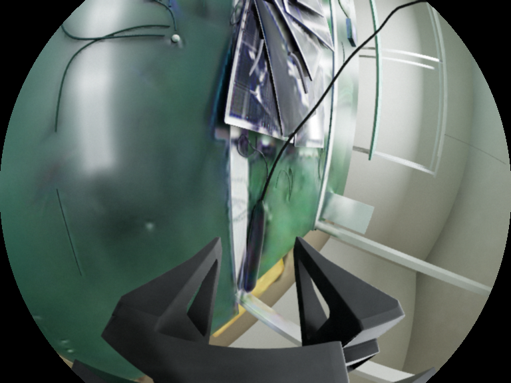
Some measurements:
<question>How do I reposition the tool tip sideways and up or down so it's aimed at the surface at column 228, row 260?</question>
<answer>5.5 cm to the left, 17.5 cm down.</answer>
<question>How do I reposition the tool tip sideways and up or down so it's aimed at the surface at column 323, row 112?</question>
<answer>17.2 cm to the right, 8.3 cm up.</answer>
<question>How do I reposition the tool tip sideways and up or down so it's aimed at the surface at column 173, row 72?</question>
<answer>8.9 cm to the left, 12.9 cm up.</answer>
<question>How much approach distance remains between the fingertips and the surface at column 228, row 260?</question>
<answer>13.4 cm.</answer>
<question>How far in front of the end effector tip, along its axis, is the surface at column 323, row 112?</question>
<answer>38.1 cm.</answer>
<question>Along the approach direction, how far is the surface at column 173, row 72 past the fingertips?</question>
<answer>9.7 cm.</answer>
